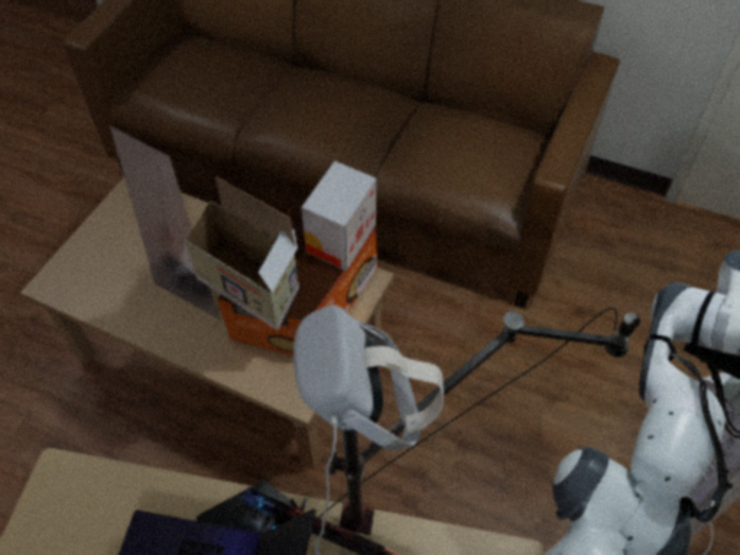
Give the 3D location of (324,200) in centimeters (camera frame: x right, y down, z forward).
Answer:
(-12.5, -21.2, 213.6)

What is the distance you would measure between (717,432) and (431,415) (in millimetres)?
441

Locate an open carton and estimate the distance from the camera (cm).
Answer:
(268,275), 198.4 cm

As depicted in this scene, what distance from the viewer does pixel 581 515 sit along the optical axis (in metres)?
1.140

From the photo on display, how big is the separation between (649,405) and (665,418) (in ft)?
0.219

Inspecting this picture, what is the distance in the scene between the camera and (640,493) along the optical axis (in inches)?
44.88

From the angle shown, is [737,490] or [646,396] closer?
[646,396]

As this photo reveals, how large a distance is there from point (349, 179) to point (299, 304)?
374 mm

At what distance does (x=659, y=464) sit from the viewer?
111.1cm

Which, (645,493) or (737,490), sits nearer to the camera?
(645,493)

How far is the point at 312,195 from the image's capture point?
7.040 ft

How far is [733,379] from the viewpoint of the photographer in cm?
160.6

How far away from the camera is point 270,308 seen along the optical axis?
2.054 meters

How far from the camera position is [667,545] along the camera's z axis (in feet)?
3.701

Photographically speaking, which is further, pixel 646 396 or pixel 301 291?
pixel 301 291

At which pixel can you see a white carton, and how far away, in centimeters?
(330, 226), 211.7 centimeters

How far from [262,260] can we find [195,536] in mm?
845

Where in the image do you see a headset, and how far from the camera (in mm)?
[327,369], 1116 mm

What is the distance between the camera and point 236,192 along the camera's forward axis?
2.045m

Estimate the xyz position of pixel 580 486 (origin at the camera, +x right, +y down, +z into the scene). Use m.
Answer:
(0.309, 0.307, 1.144)
